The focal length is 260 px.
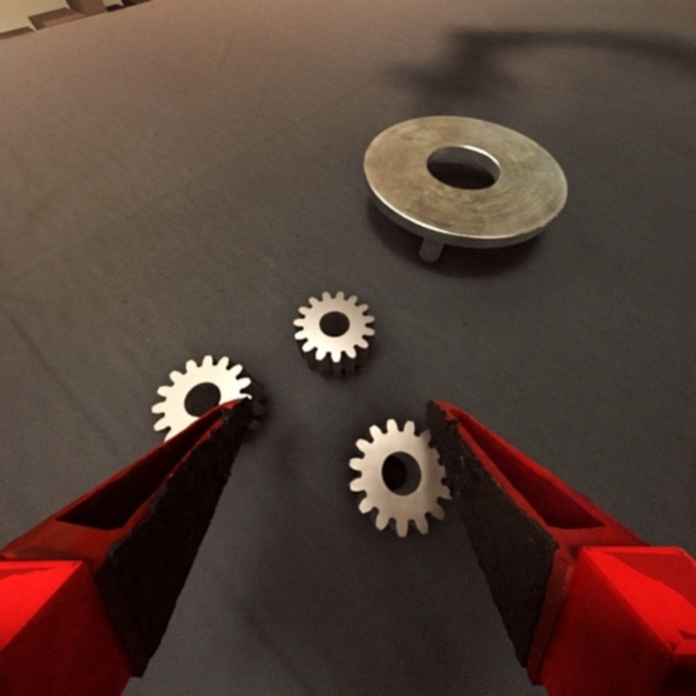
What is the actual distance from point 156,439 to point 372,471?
4.35 inches

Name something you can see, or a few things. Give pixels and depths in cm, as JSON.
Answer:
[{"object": "silver carrier plate", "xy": [520, 202], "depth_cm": 16.0}, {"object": "silver gear", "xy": [419, 483], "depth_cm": 10.0}]

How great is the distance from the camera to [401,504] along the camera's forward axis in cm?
9.7

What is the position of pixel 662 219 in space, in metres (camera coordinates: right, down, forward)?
(0.255, -0.104, 0.207)

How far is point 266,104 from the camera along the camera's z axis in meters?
0.279

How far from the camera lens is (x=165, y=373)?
5.68 inches

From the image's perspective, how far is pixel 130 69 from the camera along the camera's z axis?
312 millimetres

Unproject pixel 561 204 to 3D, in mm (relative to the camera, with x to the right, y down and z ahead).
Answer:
(134, -90, 160)

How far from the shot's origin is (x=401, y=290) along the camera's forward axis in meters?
0.172

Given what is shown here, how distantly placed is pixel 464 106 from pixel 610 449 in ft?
1.165

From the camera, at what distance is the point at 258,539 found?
112 millimetres

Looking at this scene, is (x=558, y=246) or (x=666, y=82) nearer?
(x=558, y=246)

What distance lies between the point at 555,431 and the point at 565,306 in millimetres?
86

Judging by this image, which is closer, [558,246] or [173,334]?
[173,334]

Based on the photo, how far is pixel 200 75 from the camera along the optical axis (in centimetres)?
30.7

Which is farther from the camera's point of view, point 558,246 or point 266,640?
point 558,246

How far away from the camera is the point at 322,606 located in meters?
0.103

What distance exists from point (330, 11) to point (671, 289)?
61.3 centimetres
